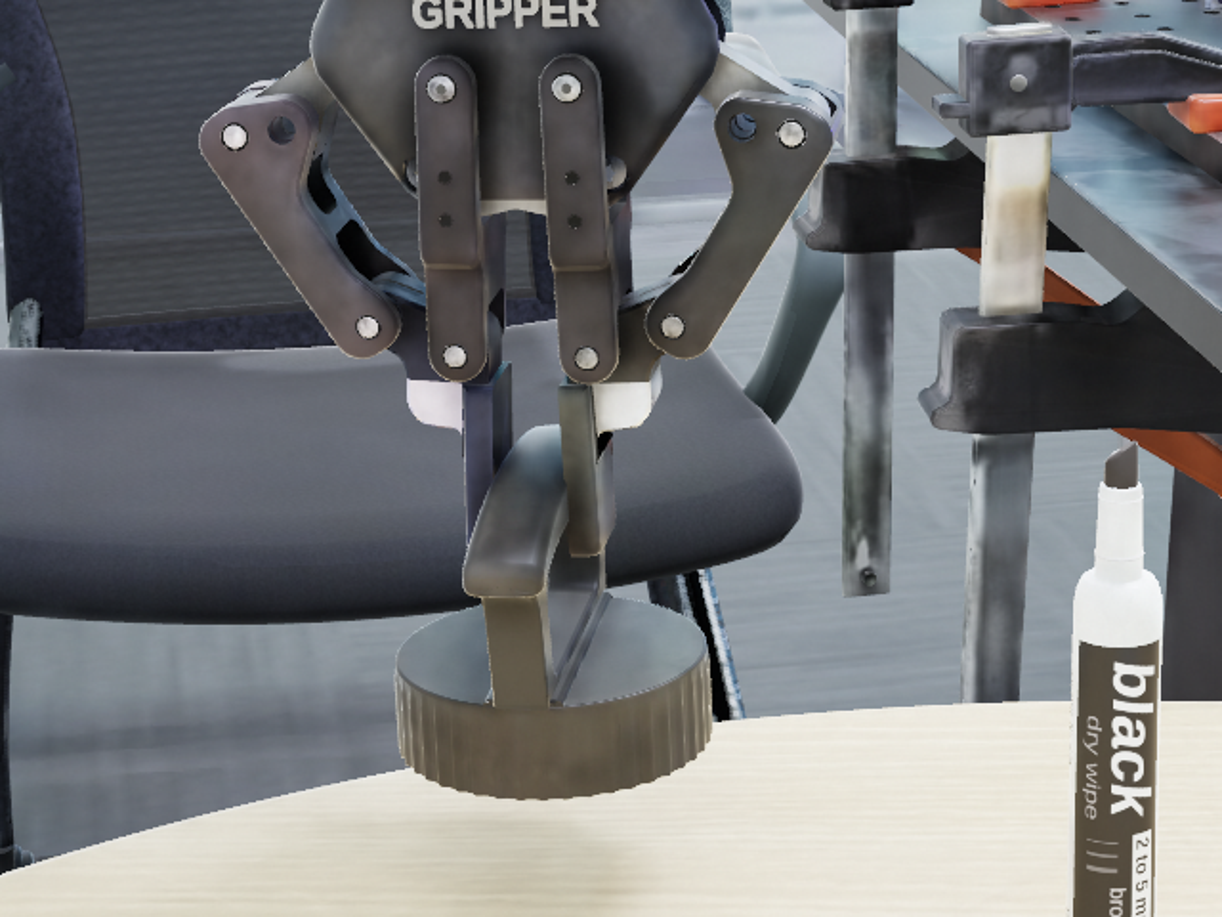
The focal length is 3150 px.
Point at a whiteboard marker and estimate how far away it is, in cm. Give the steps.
Pixel: (1119, 650)
Edge pixels: (1071, 678), (1160, 680)
Apparent size = sqrt((1160 - 1071)^2 + (680 - 678)^2) = 89 px
True size: about 1.7 cm
Depth = focal length * true size / apparent size = 3150 * 1.7 / 89 = 60.2 cm
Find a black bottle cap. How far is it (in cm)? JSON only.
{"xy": [482, 688], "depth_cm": 66.7}
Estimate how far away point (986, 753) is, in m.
0.753
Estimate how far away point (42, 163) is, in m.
2.031
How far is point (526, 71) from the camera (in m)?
0.635
